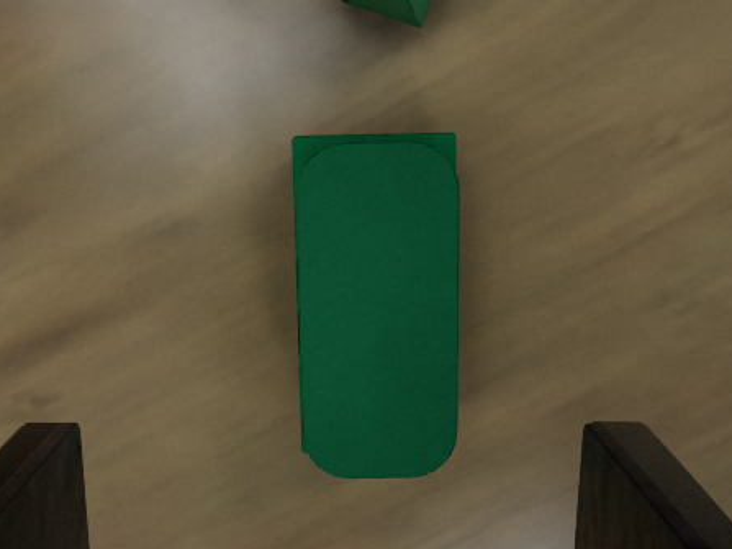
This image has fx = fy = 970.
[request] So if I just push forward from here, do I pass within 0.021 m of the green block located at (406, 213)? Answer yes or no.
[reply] no
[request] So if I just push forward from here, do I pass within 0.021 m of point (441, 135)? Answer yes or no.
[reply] no
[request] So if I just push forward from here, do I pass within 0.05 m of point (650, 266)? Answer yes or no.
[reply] no
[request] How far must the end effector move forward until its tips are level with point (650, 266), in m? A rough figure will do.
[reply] 0.11
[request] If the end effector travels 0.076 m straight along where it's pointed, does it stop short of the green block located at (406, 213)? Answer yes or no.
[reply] no
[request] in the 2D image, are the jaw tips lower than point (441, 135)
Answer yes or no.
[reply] yes
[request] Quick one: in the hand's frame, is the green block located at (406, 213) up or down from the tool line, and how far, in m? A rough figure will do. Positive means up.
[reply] 0.03
